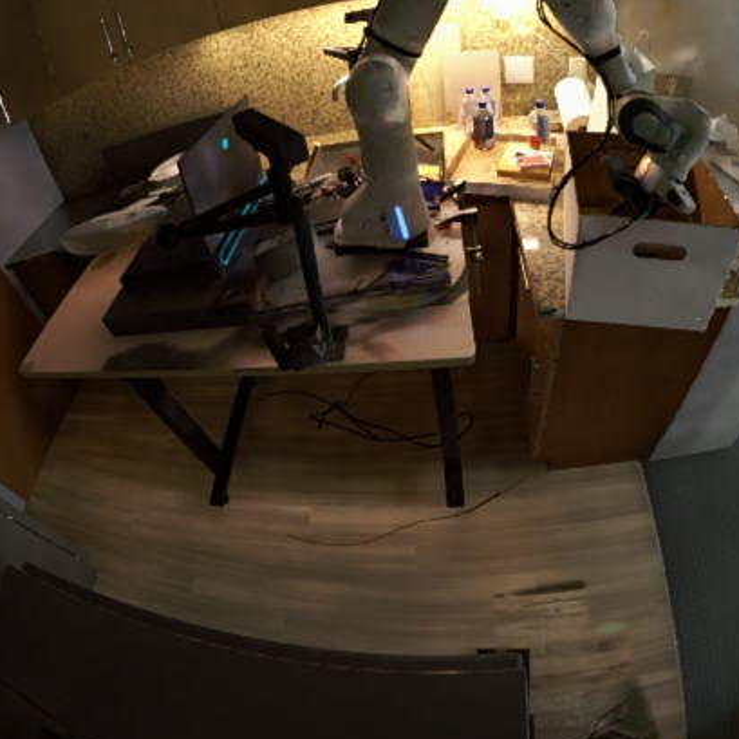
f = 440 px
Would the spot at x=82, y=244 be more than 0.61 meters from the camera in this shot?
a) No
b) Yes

b

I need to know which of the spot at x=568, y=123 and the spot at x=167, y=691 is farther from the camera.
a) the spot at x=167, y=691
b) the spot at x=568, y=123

b

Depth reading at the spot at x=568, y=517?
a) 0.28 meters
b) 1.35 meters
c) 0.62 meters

b

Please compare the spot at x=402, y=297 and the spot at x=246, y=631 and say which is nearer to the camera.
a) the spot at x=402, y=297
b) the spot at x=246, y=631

a

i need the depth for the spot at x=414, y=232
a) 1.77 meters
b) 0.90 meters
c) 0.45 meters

b

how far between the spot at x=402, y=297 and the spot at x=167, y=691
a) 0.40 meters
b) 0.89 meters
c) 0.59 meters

b

